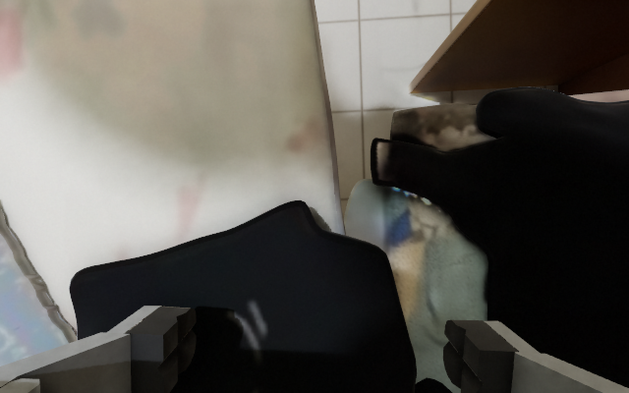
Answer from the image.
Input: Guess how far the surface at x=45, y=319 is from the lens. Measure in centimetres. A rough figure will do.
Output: 12 centimetres
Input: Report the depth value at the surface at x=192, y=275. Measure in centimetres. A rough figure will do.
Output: 10 centimetres
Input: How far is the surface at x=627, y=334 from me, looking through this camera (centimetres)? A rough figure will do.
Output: 14 centimetres
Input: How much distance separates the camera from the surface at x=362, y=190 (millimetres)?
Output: 272 millimetres
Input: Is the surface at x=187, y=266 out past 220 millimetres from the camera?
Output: nope
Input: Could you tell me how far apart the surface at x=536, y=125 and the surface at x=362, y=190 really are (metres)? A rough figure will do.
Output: 0.16 metres
